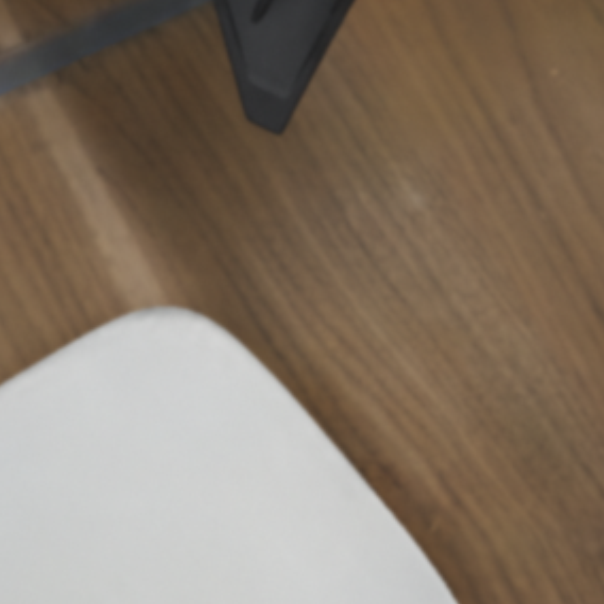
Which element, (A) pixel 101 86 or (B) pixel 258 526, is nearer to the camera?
(B) pixel 258 526

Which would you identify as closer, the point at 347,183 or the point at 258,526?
the point at 258,526

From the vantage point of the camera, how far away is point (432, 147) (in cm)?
135.6

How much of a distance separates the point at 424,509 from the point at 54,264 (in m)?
0.175

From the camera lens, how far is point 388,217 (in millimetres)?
1339

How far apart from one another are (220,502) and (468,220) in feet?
0.469

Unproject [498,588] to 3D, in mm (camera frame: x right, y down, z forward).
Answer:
(63, 91, 1237)

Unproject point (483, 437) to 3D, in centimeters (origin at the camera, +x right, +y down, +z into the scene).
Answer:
(6.0, 4.5, 127.5)

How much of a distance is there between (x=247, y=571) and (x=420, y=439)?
0.076 metres

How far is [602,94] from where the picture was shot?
53.46 inches

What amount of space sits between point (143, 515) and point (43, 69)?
0.213m

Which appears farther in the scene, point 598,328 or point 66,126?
point 66,126

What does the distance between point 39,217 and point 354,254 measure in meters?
0.117

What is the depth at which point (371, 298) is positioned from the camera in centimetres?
131.9

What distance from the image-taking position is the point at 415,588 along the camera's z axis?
4.000 ft

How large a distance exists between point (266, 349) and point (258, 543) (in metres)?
0.085

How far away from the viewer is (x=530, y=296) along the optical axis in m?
1.308

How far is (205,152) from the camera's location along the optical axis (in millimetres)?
1372

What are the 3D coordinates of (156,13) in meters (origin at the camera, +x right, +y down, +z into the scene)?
(-0.054, -0.106, 1.418)

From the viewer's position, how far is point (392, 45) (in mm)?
1389

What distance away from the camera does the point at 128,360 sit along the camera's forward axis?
1.294 meters
